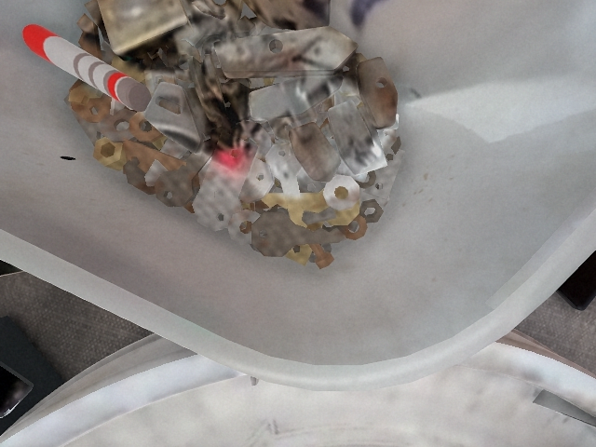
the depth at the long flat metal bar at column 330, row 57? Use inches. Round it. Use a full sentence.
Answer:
The estimated depth of the long flat metal bar at column 330, row 57 from the camera is 3 inches.
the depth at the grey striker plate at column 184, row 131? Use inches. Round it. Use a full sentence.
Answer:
The estimated depth of the grey striker plate at column 184, row 131 from the camera is 3 inches.
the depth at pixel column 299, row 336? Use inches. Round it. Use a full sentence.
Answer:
The estimated depth of pixel column 299, row 336 from the camera is 2 inches.
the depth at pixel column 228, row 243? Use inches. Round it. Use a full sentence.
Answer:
The estimated depth of pixel column 228, row 243 from the camera is 3 inches.
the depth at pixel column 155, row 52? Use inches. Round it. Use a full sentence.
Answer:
The estimated depth of pixel column 155, row 52 from the camera is 3 inches.
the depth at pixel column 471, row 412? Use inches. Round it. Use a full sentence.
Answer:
The estimated depth of pixel column 471, row 412 from the camera is 4 inches.
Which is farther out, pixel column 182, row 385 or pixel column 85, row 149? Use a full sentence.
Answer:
For pixel column 182, row 385 versus pixel column 85, row 149, the deeper object is pixel column 85, row 149.
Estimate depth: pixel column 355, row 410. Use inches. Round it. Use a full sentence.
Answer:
The distance from the camera to pixel column 355, row 410 is 4 inches.
